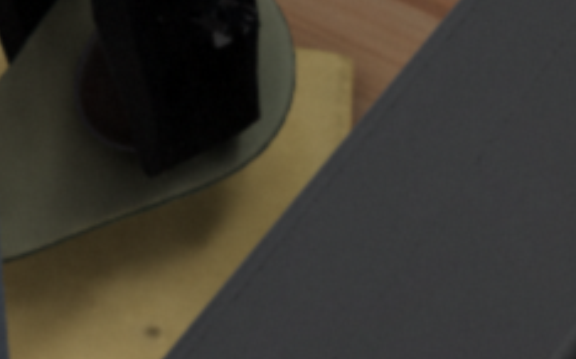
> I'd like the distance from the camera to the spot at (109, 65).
71.8 centimeters
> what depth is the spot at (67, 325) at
74.3 centimeters
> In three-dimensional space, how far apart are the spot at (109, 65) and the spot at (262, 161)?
6.8 centimeters
